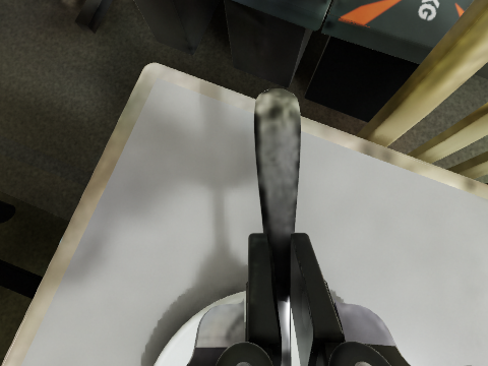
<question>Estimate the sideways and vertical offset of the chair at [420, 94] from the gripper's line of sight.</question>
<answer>Right: 130 mm; up: 43 mm</answer>
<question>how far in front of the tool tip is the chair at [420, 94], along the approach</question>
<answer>Approx. 136 mm</answer>
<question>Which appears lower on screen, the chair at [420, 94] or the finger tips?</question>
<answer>The finger tips</answer>
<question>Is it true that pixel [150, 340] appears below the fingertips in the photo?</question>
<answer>Yes</answer>
